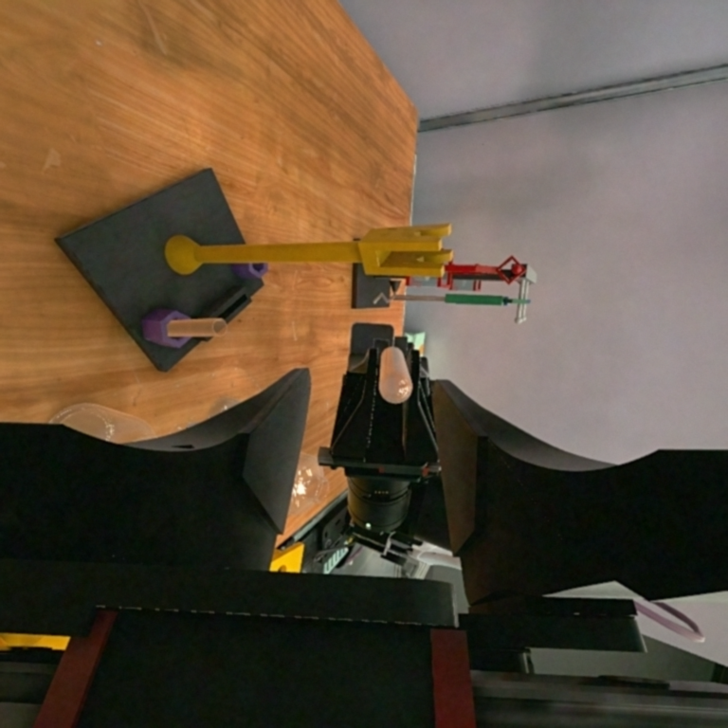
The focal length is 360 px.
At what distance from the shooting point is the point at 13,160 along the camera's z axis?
219 mm

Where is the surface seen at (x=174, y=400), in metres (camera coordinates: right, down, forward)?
(-0.174, 0.034, 0.334)

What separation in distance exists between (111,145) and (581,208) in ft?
2.472

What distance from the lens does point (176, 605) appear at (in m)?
0.029

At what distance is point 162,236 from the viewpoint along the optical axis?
0.292m

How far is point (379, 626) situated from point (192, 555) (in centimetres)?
5.4

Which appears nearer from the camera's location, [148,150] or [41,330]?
[41,330]

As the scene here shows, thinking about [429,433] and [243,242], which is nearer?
[429,433]

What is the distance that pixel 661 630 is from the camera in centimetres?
73.5

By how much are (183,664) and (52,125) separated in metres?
0.328

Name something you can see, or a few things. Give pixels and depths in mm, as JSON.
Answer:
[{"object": "lantern", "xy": [455, 269], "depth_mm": 444}, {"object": "black stand", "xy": [156, 234], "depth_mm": 288}, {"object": "test tube", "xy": [398, 392], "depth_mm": 131}]

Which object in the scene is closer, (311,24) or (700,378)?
(311,24)

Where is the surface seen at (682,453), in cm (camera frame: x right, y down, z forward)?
(3.2, 0.9, 3.7)

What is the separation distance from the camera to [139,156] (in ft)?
0.923

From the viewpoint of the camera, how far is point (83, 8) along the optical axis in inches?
9.43

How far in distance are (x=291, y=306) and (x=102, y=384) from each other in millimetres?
231

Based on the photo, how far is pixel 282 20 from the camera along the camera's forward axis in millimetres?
390

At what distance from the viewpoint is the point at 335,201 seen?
1.701 ft
